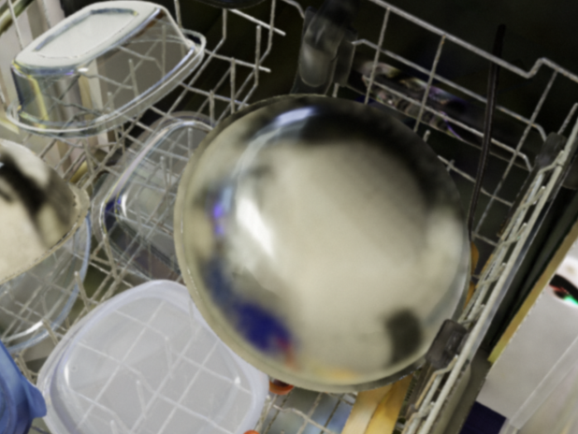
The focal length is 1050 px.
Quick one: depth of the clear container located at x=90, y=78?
0.919 metres.
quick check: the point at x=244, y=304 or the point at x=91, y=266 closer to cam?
The point at x=244, y=304.
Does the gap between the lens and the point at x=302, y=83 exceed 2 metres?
No.
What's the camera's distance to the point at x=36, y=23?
1.200 metres.
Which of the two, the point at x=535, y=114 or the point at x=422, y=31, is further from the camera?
The point at x=422, y=31.
